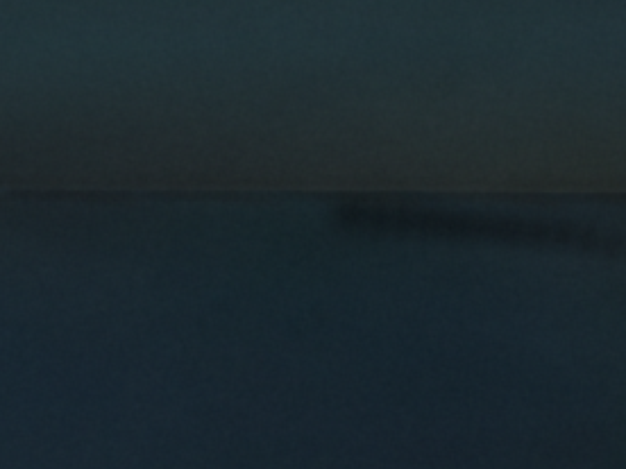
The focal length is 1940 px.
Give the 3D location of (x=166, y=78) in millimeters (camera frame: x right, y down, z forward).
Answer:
(-9, -10, 123)

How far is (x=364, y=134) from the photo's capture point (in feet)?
0.376

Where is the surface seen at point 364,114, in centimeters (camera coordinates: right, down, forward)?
(0.3, -0.7, 11.8)

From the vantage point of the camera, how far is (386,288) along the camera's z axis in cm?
11.0

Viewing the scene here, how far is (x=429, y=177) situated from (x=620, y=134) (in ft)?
0.044

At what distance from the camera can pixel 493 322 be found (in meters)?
0.111

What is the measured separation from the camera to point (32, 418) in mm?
114

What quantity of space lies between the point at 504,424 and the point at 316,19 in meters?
0.034

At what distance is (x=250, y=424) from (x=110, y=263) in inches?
0.52

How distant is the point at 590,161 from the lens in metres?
0.111

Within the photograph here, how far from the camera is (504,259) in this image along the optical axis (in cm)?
10.9

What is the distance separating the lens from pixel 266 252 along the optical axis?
109mm

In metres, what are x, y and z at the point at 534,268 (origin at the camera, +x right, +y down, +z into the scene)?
(0.012, 0.002, 0.110)

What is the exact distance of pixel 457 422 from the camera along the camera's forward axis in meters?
0.114

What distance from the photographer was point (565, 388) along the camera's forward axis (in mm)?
113

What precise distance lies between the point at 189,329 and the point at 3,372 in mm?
11
